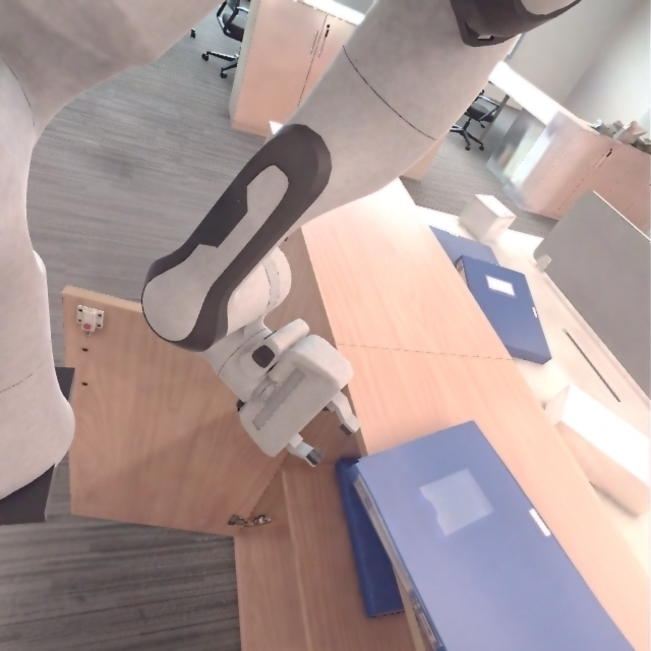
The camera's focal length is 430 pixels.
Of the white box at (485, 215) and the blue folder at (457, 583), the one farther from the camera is the white box.
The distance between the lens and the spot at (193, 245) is 38.8 cm.
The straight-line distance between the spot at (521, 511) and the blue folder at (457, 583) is 15.8 cm.
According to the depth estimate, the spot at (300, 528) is 91.4 cm from the camera.
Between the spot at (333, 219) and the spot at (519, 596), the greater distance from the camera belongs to the spot at (333, 219).
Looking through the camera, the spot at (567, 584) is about 53.2 cm away.
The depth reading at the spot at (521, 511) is 58.5 cm.
